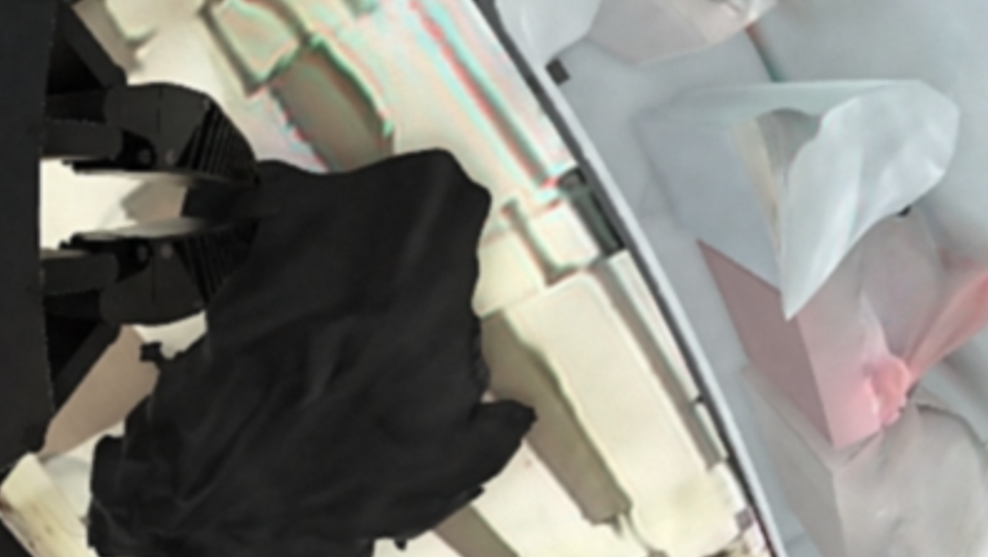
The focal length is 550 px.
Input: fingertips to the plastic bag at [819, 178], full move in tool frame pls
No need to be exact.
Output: 0.29 m to the right, 0.02 m up, 0.15 m forward.
